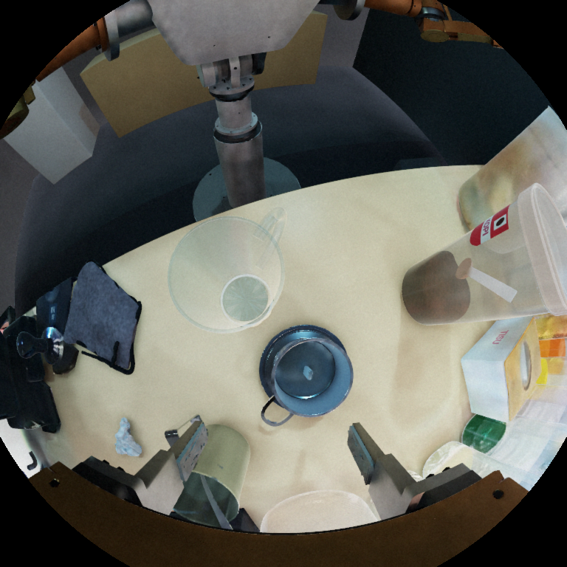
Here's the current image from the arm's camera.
**Tell me the distance from the viewpoint to the tissue box at pixel (487, 362). No need to be exact.**
18 centimetres

**How much further from the lens than the clear plastic coffee jar at pixel (491, 250) is the clear glass mug at pixel (215, 273)? No need to be exact.**
8 centimetres

**What's the distance from my viewpoint to the tamper at pixel (46, 346)? No need to be exact.**
18 centimetres

